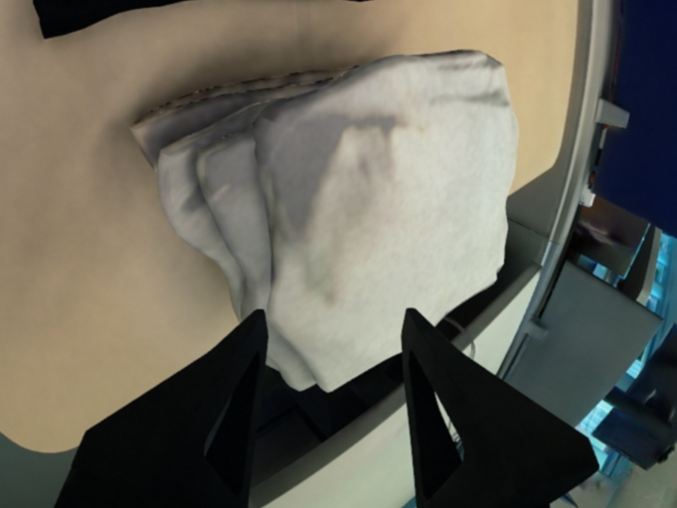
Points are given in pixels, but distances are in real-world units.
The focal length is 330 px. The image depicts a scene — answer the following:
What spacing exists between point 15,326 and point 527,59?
0.572 metres

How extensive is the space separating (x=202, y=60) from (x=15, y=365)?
0.699 ft

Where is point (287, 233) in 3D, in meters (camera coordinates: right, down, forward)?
(-0.019, -0.008, 0.124)

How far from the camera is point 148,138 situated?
11.9cm

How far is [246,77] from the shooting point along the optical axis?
163 millimetres

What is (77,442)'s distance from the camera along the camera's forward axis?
0.583 feet

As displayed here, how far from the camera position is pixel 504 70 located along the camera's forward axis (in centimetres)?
14.1

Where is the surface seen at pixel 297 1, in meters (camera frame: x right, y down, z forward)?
(-0.024, -0.147, 0.155)

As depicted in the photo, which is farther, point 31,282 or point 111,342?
point 111,342

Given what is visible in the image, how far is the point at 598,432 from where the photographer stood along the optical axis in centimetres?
95.5

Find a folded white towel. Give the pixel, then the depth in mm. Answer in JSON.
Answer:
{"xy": [404, 223], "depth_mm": 152}

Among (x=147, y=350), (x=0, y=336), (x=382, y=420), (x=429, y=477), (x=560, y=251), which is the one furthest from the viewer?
(x=560, y=251)

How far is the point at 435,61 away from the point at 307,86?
6.3 centimetres

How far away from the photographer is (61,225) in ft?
0.428

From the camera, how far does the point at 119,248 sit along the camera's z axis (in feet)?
0.521

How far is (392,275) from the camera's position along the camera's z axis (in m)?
0.166

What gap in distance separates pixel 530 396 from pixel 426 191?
3.629 feet

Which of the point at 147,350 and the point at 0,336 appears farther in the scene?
the point at 147,350
